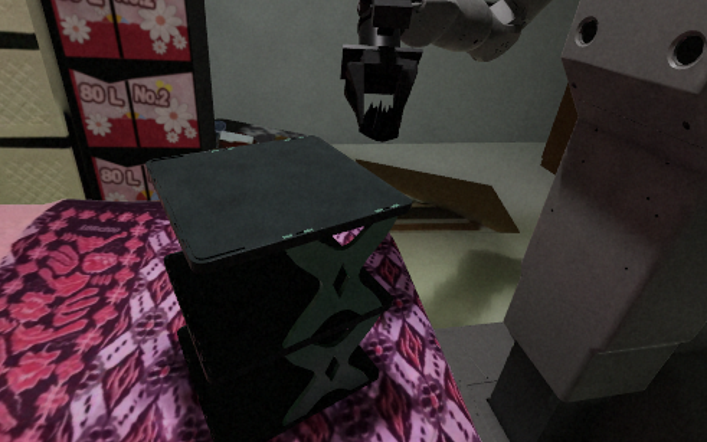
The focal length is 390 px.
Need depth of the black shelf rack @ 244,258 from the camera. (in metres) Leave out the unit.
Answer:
0.310
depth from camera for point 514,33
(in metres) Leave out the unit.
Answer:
0.840
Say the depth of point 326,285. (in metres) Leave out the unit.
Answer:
0.387
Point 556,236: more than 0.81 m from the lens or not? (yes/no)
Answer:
no
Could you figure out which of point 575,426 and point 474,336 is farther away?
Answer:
point 474,336
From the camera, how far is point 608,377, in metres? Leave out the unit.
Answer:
0.616
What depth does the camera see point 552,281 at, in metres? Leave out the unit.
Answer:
0.626
